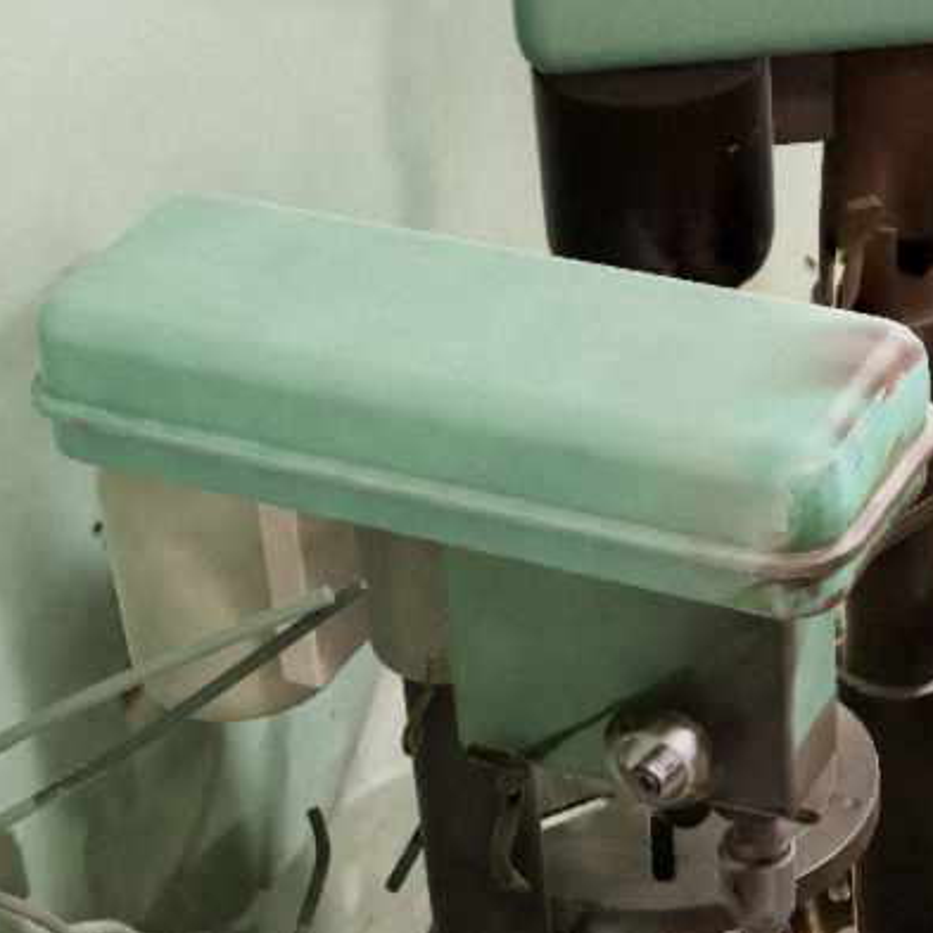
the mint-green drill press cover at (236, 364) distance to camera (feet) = 5.1
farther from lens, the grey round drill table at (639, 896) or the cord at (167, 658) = grey round drill table
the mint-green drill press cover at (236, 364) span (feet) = 1.5
